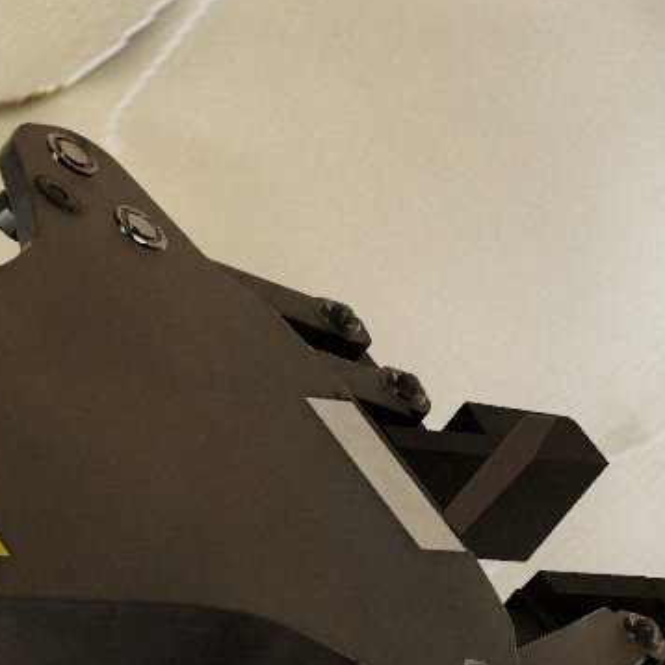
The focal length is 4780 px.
How far is it from the point at x=142, y=448 over to the point at x=227, y=418? [centimetres]

Straight line: 1.7 centimeters.

what is distance of the point at x=227, y=418 to the camera
[centimetres]

43.7 centimeters from the camera.

Camera distance of the point at x=452, y=591? [centimetres]

Looks like 43.8 centimeters.

Compute the depth of the point at x=214, y=314 in camera coordinates. [centimetres]

Looks like 45.2 centimeters.

Relative to the camera, is the point at x=38, y=617 nearer than the point at x=443, y=485?

yes

Measure how far the point at x=214, y=314 and the point at x=452, y=591 are from each other. [centimetres]

Looks like 3.7 centimeters.

distance camera the point at x=160, y=573
[centimetres]

Around 40.6 centimeters.

